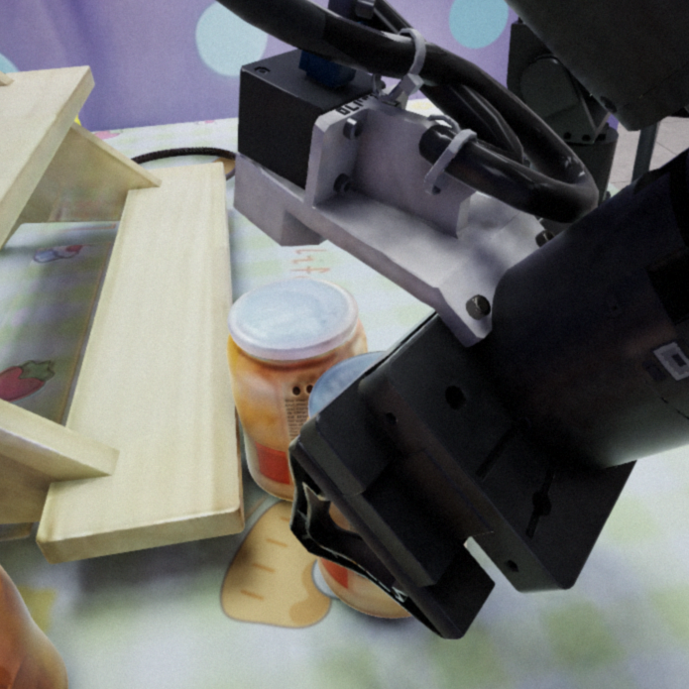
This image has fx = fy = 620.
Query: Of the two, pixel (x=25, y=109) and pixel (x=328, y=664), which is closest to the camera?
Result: Pixel (x=328, y=664)
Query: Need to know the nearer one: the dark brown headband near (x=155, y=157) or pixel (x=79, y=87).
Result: Pixel (x=79, y=87)
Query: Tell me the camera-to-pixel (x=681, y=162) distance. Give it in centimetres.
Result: 13.0 centimeters
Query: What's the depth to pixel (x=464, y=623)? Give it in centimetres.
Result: 15.0 centimeters
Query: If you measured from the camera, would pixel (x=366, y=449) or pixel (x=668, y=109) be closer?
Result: Pixel (x=668, y=109)
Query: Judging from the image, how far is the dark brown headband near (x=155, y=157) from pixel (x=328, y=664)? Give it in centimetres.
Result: 59.6 centimeters
